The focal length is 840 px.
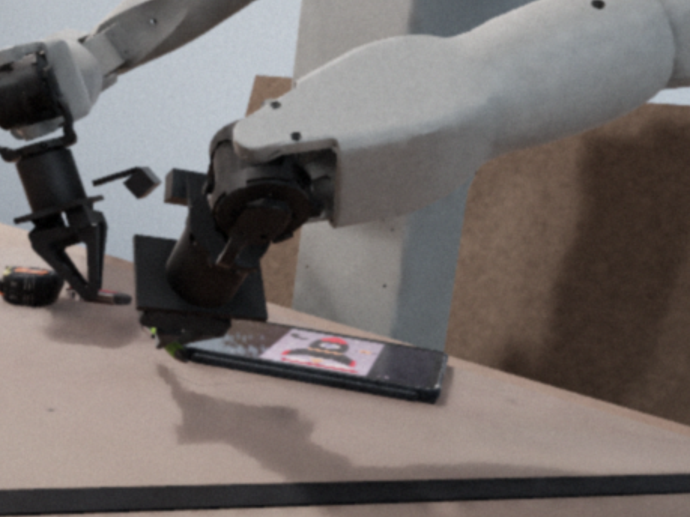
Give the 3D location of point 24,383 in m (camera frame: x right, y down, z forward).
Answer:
(-0.262, 0.103, 0.684)

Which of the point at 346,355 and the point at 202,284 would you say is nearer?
the point at 202,284

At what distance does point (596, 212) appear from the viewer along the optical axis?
62.41 inches

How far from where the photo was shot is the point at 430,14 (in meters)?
1.060

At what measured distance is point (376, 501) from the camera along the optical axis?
0.542m

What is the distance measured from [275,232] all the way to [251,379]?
26.5cm

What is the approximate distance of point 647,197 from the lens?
153.4cm

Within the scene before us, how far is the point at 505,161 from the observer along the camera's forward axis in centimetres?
171.6

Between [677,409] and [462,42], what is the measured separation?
3.484 ft

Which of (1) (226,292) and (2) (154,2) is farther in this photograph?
(2) (154,2)

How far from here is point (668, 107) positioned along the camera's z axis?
5.054 feet

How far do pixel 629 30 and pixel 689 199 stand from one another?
0.984m

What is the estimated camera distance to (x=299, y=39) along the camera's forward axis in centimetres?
113.3

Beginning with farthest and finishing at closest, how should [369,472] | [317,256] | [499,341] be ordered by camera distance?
[499,341]
[317,256]
[369,472]

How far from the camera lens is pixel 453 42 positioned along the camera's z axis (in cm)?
58.8

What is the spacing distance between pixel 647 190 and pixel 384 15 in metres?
0.720

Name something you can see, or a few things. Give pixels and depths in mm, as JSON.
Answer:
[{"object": "long black ruler", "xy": [504, 486], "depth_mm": 597}, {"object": "black tablet", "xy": [317, 349], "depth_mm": 873}]

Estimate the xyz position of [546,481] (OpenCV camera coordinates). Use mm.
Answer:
(147, 163, 616)
